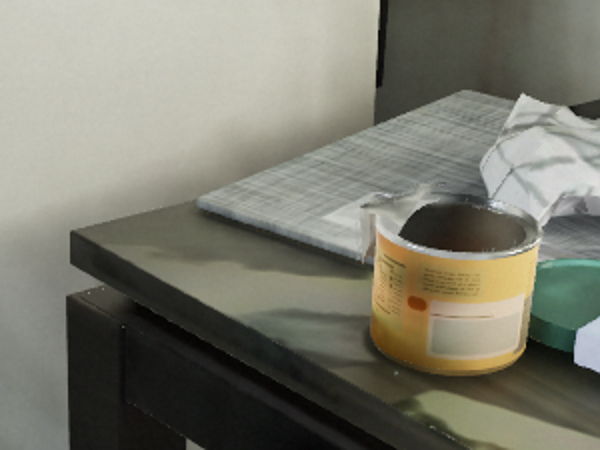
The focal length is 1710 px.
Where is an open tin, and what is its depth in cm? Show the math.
Position in the image: (429, 309)
Opposite edges: (374, 268), (531, 291)
Apparent span = √((531 - 374)² + (291 - 268)²) = 159 px
Physical span ≈ 8.0 cm
Depth = focal length · physical span / apparent span = 1710 · 8.0 / 159 = 86.0 cm
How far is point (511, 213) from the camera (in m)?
0.89
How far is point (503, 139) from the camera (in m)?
1.10
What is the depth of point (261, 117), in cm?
122.9
